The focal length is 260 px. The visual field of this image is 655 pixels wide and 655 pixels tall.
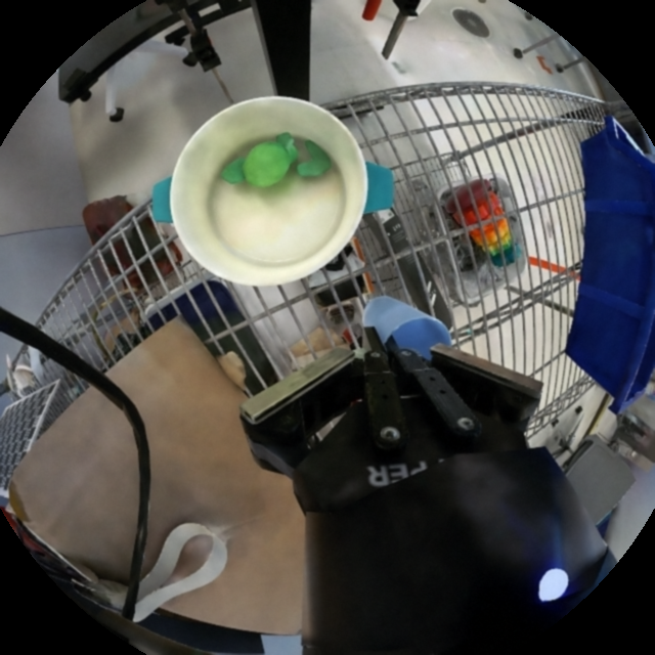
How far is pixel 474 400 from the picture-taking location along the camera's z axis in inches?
4.16

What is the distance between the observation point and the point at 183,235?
0.457 feet

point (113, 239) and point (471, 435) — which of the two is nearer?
point (471, 435)

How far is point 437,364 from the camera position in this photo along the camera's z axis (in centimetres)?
11.6

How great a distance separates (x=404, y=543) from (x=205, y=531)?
181 mm

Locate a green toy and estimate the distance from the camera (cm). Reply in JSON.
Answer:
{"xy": [265, 160], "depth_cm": 14.3}

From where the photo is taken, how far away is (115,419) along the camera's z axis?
0.413 feet

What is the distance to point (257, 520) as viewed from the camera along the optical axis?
0.191 meters

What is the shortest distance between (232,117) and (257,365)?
549 millimetres

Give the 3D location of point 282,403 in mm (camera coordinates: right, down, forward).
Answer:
(-16, 27, 89)

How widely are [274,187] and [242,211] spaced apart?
0.108ft

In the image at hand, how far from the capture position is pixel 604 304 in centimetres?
18.8

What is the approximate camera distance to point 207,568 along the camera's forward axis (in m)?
0.098

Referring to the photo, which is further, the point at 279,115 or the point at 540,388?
the point at 279,115

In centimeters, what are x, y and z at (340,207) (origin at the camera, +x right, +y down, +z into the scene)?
(1.0, -9.7, 19.2)

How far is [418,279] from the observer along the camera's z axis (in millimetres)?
709

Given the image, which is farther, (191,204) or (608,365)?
(608,365)

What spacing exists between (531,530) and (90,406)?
209 mm
